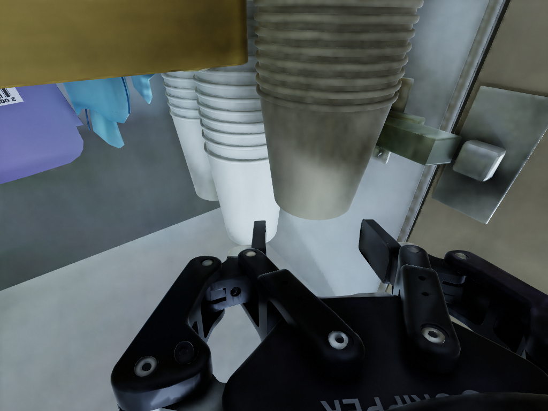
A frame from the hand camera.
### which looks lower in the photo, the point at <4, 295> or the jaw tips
In the photo, the point at <4, 295> appears lower than the jaw tips.

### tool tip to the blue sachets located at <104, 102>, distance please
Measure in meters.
It measures 0.145 m.

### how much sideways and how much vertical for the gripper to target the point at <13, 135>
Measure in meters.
Roughly 0.173 m left and 0.059 m up.

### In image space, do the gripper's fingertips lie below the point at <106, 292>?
No.

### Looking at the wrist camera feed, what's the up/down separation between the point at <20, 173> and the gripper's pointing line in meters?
Should be 0.036 m up.

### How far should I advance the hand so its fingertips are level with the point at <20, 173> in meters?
0.017 m ahead.

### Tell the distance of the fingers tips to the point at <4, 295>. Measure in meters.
The point at <4, 295> is 0.386 m away.

